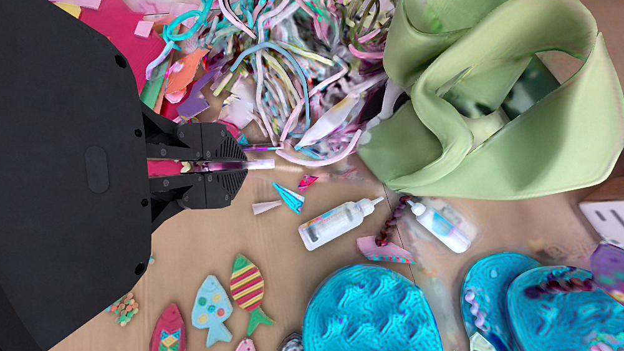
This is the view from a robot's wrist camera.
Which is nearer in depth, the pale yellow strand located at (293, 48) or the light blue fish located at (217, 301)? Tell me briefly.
The light blue fish, it seems.

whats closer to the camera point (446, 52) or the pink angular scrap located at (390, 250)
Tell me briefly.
Point (446, 52) is closer to the camera.

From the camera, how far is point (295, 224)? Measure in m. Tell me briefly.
The camera is 0.248 m from point (295, 224).

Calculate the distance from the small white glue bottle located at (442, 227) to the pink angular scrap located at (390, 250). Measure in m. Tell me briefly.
Roughly 0.069 m in a straight line.

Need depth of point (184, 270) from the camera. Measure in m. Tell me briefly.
Looks like 0.223 m.

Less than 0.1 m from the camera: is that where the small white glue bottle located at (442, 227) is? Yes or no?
No

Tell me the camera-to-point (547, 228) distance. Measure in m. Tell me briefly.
Point (547, 228) sits about 0.279 m away.

